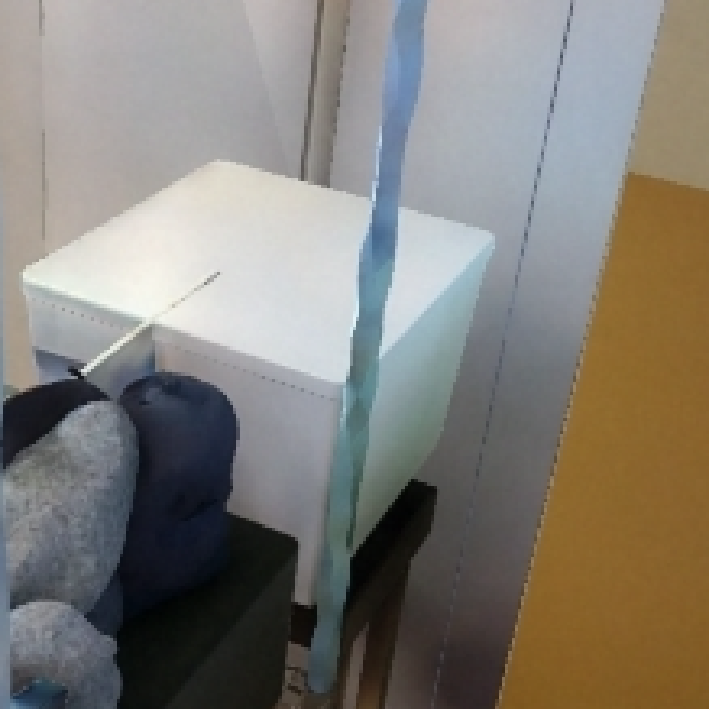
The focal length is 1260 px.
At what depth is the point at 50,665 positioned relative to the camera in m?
0.799

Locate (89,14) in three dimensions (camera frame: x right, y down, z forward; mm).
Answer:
(-374, -478, 1765)

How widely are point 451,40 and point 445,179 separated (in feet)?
0.570

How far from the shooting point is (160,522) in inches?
37.72

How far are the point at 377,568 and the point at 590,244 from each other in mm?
508

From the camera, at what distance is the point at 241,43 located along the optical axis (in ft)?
5.492

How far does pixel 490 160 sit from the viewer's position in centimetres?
158.0

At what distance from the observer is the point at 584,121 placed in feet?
4.949

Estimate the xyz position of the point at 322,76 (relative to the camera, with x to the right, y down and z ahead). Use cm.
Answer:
(-4.3, -35.8, 163.4)

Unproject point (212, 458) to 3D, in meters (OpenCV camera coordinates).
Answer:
(-0.110, 0.080, 0.964)

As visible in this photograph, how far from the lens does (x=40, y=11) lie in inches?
70.81

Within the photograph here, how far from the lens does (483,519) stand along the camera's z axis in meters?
1.801

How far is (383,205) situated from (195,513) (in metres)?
0.282

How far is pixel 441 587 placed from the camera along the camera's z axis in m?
1.885

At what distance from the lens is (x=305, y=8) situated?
1611mm

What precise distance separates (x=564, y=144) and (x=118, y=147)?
0.671 metres
